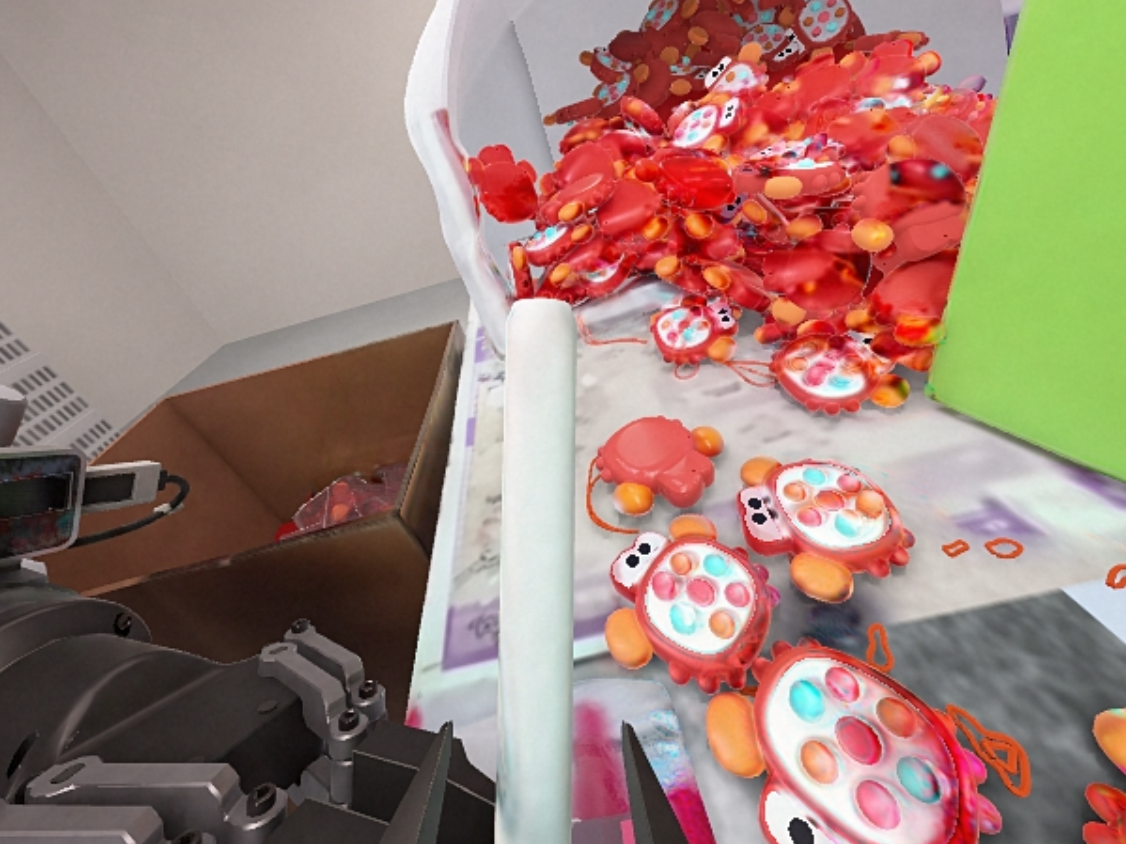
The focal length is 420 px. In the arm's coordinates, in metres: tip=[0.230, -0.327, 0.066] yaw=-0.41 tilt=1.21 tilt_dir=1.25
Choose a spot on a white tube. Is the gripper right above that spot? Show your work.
White tube: at (549, 442)
Where the gripper would land: (561, 760)
Offset right in the image ≈ 0.014 m (measured in the arm's xy plane; from this camera angle, the point appears left of the landing spot)
Offset up in the image ≈ 0.031 m
Image right, in the arm's axes = (cos(yaw), sin(yaw)) = (cos(-0.41), sin(-0.41)) = (0.917, -0.399)
Image up, in the arm's axes = (-sin(yaw), cos(yaw)) = (0.399, 0.917)
Move = offset right × image right + offset up × image up = 0.014 × (0.917, -0.399) + 0.031 × (0.399, 0.917) = (0.025, 0.023) m
Goal = tip + move = (0.230, -0.327) + (0.025, 0.023) = (0.255, -0.304) m
Length of the move = √(0.025² + 0.023²) = 0.034 m
Lined up (within 0.02 m)? 0.034 ≥ 0.02, so no
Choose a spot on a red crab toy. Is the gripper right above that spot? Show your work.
Red crab toy: at (824, 512)
Where the gripper would land: (561, 760)
Offset right in the image ≈ 0.153 m
Offset up in the image ≈ 0.155 m
Image right, in the arm's axes = (cos(yaw), sin(yaw)) = (cos(-0.41), sin(-0.41)) = (0.917, -0.399)
Image up, in the arm's axes = (-sin(yaw), cos(yaw)) = (0.399, 0.917)
Move = offset right × image right + offset up × image up = 0.153 × (0.917, -0.399) + 0.155 × (0.399, 0.917) = (0.202, 0.081) m
Goal = tip + move = (0.230, -0.327) + (0.202, 0.081) = (0.432, -0.246) m
Length of the move = √(0.202² + 0.081²) = 0.218 m
Lined up (within 0.02 m)? 0.218 ≥ 0.02, so no
